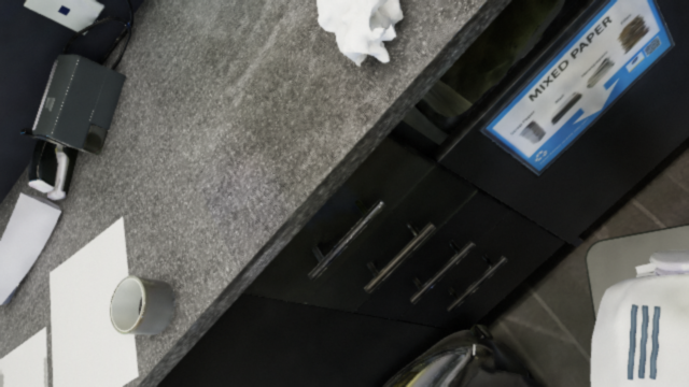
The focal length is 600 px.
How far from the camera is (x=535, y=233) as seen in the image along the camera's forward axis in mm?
1201

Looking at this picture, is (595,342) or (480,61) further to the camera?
(480,61)

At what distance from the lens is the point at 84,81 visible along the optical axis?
1.052 metres

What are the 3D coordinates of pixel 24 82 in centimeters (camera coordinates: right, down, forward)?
(-60.8, -21.2, 114.0)

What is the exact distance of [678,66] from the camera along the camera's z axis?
100.3 cm

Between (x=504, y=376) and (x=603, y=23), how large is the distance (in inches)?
29.61

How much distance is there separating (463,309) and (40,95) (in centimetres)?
96.5

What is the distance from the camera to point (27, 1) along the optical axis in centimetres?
103.7

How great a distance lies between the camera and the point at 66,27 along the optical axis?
3.634ft

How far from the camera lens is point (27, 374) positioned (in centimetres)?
104.4

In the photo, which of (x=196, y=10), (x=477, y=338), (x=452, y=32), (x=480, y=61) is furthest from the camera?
(x=480, y=61)

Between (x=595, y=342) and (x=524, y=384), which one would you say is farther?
(x=524, y=384)

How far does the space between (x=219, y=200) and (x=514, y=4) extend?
31.19 inches

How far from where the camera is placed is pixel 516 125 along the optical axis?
2.906 feet

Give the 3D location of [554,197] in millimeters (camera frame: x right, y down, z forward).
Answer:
(392, 7, 1118)

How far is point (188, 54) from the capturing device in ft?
3.281

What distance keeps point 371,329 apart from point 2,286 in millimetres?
700

